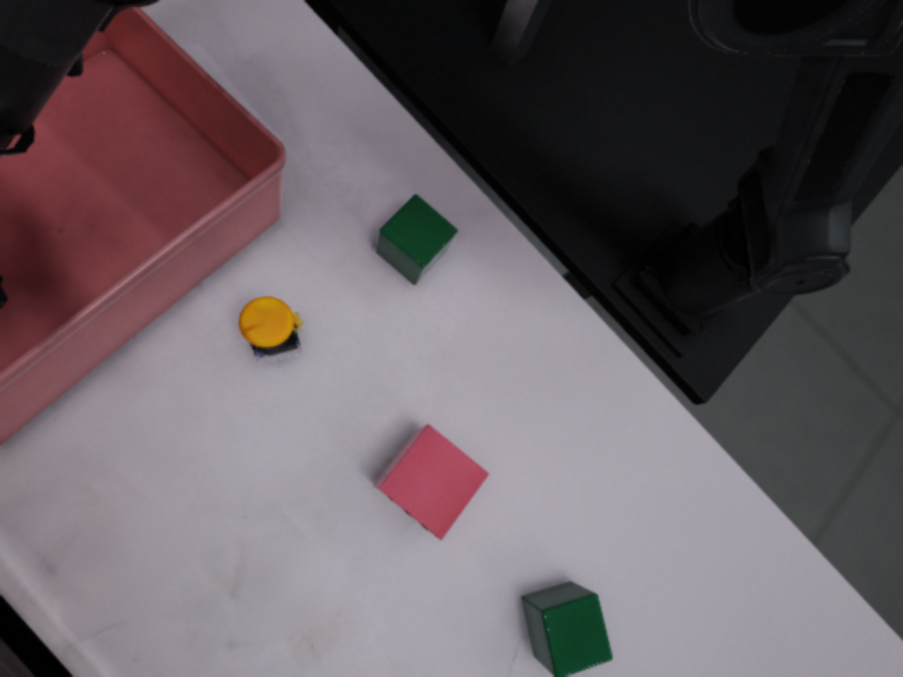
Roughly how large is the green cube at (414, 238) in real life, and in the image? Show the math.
Physical size ≈ 6.4 cm
Endpoints: (390, 265), (438, 213)
Size in the image = sqrt((438 - 390)^2 + (265 - 213)^2) = 71 px
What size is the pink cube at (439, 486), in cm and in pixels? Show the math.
Physical size ≈ 7.0 cm
Endpoints: (398, 453), (465, 507)
Size in the image = sqrt((465 - 398)^2 + (507 - 453)^2) = 86 px
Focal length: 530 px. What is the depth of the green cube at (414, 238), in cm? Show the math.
Depth = focal length * physical size / size in the image = 530 * 6.4 / 71 = 47.8 cm
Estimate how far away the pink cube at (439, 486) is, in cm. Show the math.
Depth = focal length * physical size / size in the image = 530 * 7.0 / 86 = 43.1 cm
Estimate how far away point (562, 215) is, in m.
0.544
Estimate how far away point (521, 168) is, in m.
0.546
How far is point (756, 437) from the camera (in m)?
1.382
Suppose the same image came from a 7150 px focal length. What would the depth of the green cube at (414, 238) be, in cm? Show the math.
Depth = focal length * physical size / size in the image = 7150 * 6.4 / 71 = 644.5 cm
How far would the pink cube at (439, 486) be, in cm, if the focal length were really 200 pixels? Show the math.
Depth = focal length * physical size / size in the image = 200 * 7.0 / 86 = 16.3 cm
